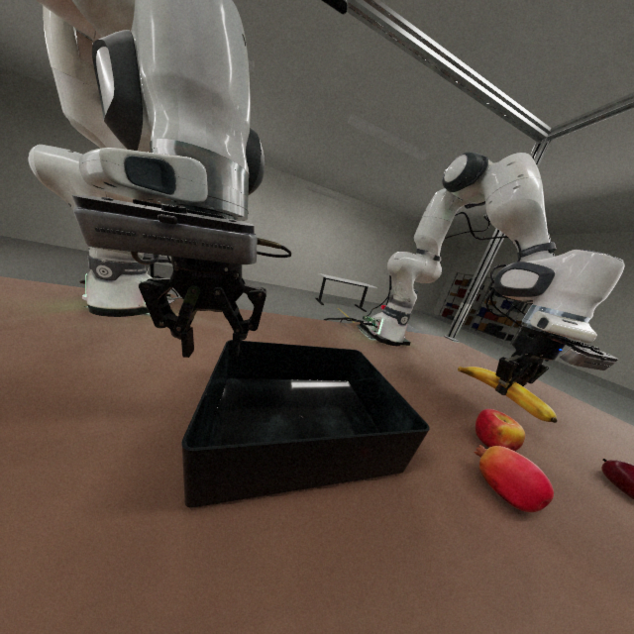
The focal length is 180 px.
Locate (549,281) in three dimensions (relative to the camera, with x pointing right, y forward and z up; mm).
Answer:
(520, 410, 79)

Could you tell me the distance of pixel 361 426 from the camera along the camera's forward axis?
365 mm

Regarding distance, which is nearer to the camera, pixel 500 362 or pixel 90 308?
pixel 500 362

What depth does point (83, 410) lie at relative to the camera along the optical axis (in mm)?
281

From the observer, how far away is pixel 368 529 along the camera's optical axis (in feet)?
0.736

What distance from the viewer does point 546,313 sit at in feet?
1.334

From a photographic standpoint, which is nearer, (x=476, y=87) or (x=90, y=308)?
(x=90, y=308)

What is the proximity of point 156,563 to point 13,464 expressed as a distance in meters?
0.211

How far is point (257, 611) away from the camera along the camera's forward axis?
0.518ft

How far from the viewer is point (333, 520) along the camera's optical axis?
0.225 metres

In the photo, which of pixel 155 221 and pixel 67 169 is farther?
pixel 67 169

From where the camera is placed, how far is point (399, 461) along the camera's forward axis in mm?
278

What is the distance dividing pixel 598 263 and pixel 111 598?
82.1 centimetres

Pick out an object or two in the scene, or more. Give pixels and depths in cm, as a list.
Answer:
- pink red fruit (524, 482): 26.9 cm
- red apple (487, 424): 39.0 cm
- yellow banana (539, 407): 40.3 cm
- black box (243, 449): 19.0 cm

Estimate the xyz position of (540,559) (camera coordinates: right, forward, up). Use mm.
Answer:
(286, 234, -310)

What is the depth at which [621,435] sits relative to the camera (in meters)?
0.562

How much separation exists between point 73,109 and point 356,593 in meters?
0.923

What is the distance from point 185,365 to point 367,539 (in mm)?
447
